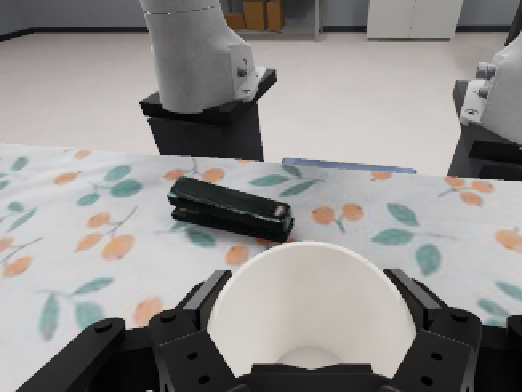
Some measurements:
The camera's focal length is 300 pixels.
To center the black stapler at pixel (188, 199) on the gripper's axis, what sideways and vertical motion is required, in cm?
To center the black stapler at pixel (188, 199) on the tool axis, the gripper moves 10.4 centimeters to the left and 1.9 centimeters up.
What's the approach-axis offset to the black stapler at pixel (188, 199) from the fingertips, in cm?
It's 12.3 centimeters.
